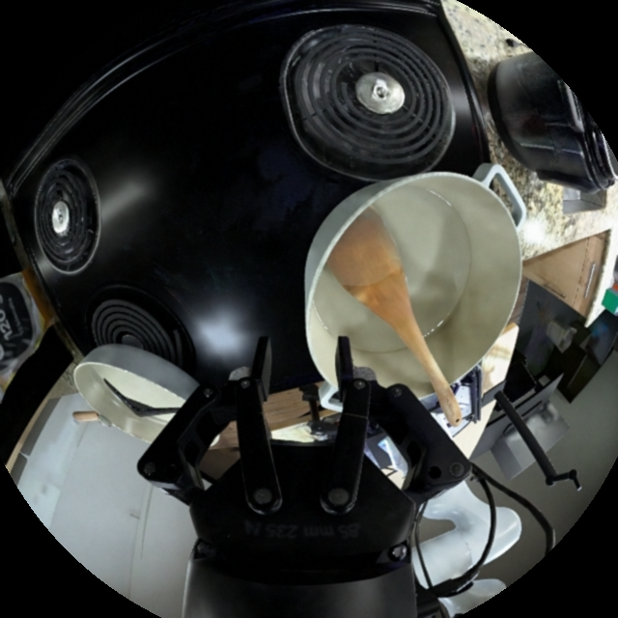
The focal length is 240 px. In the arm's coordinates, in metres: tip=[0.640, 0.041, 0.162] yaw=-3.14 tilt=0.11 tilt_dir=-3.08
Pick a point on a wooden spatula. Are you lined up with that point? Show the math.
Wooden spatula: pixel (388, 294)
Going straight down, the gripper lands at: (293, 270)
Offset right in the image ≈ 0.106 m
Offset up in the image ≈ -0.015 m
Image right, in the arm's axes = (cos(yaw), sin(yaw)) = (cos(-3.14), sin(-3.14)) = (-1.000, -0.002)
Image up, in the arm's axes = (-sin(yaw), cos(yaw)) = (0.002, -1.000)
Move = offset right × image right + offset up × image up = 0.106 × (-1.000, -0.002) + (-0.015) × (0.002, -1.000) = (-0.106, 0.015) m
Target = tip + move = (0.640, 0.041) + (-0.106, 0.015) = (0.534, 0.056) m
Distance to move = √((-0.106)² + 0.015²) = 0.107 m
Lined up (within 0.02 m)? 0.107 ≥ 0.02, so no
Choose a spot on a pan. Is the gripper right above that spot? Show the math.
Pan: pixel (163, 391)
Going straight down, the gripper lands at: (293, 270)
Offset right in the image ≈ -0.241 m
Offset up in the image ≈ -0.202 m
Image right, in the arm's axes = (cos(yaw), sin(yaw)) = (cos(-3.14), sin(-3.14)) = (-1.000, -0.002)
Image up, in the arm's axes = (-sin(yaw), cos(yaw)) = (0.002, -1.000)
Move = offset right × image right + offset up × image up = -0.241 × (-1.000, -0.002) + (-0.202) × (0.002, -1.000) = (0.241, 0.202) m
Target = tip + move = (0.640, 0.041) + (0.241, 0.202) = (0.881, 0.243) m
Distance to move = √(0.241² + 0.202²) = 0.314 m
Lined up (within 0.02 m)? 0.314 ≥ 0.02, so no
